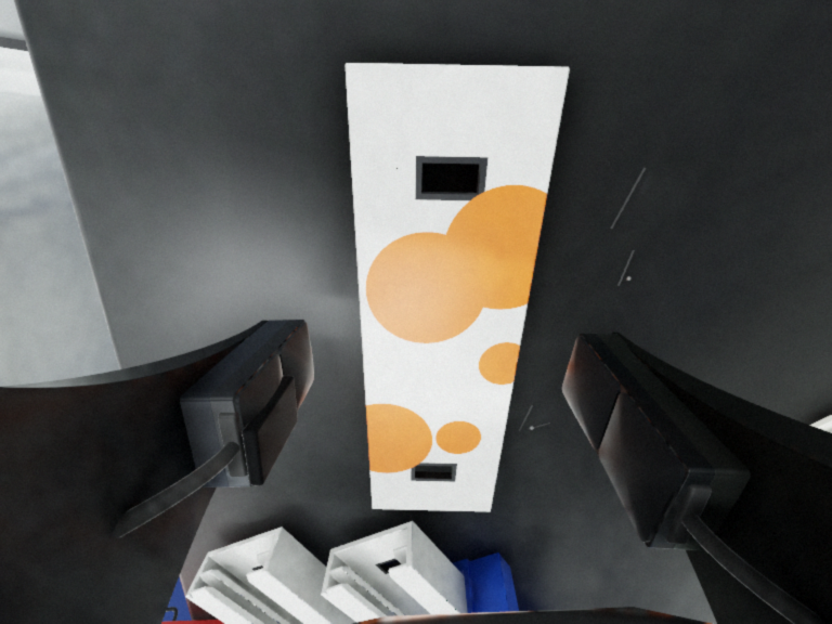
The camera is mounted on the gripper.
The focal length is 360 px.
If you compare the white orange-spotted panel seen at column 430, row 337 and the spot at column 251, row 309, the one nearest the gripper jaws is the white orange-spotted panel seen at column 430, row 337.
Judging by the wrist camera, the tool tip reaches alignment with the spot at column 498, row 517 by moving down.
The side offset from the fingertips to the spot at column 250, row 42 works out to 4.8 cm to the left.
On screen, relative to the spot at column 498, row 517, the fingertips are higher.
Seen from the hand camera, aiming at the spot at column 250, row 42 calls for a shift up.
